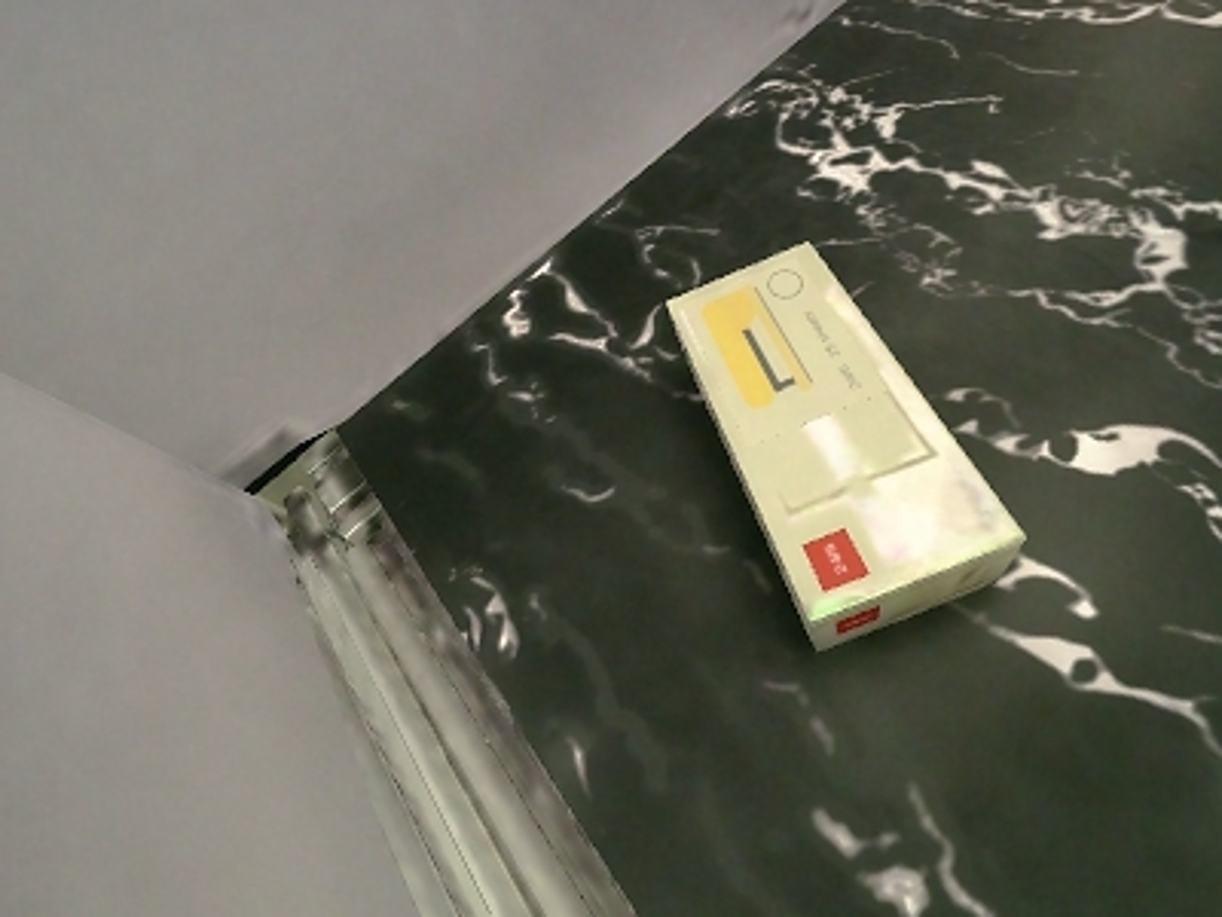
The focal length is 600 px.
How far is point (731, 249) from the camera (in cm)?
25.8
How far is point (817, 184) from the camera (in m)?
0.265
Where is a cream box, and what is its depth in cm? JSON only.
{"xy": [881, 518], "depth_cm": 14.5}
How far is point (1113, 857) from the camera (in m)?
0.128
